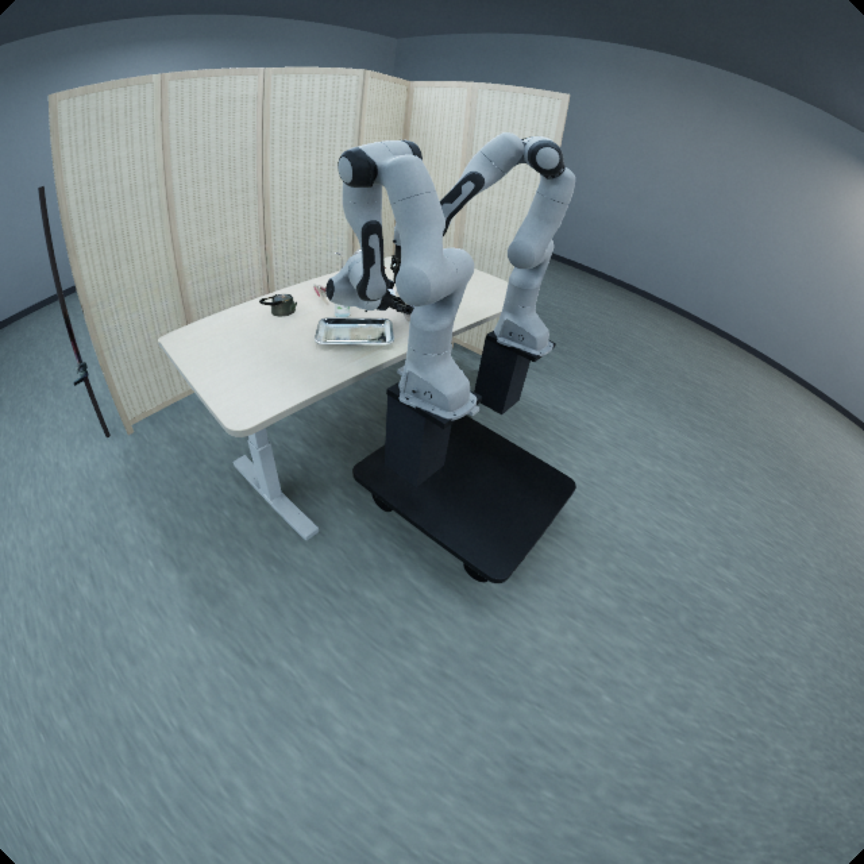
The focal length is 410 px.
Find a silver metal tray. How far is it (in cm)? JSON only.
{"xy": [339, 330], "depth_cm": 137.4}
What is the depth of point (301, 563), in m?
1.458
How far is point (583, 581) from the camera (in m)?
1.522
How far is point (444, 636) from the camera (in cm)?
131.0
